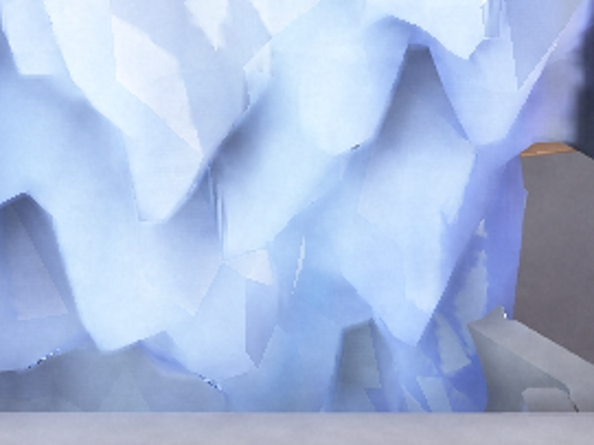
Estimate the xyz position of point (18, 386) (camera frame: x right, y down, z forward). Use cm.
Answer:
(-4.0, 2.3, 15.8)

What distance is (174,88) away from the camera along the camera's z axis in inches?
4.73

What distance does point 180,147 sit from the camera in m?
0.12

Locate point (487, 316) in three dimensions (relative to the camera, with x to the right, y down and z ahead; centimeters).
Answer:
(2.6, 1.3, 15.8)

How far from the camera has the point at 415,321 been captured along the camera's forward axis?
137 mm

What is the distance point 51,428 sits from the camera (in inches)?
4.67

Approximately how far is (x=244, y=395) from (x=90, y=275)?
0.03 meters

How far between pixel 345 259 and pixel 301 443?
3.3 centimetres

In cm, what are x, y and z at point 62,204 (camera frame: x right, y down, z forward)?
(-2.9, -0.2, 13.8)

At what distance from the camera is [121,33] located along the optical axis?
0.12 meters

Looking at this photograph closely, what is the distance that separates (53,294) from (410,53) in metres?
0.06

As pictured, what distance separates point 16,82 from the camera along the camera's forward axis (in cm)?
13.3

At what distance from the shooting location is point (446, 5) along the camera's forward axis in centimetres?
11.5

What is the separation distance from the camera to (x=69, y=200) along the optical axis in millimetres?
137

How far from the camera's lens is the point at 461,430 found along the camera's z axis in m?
0.12
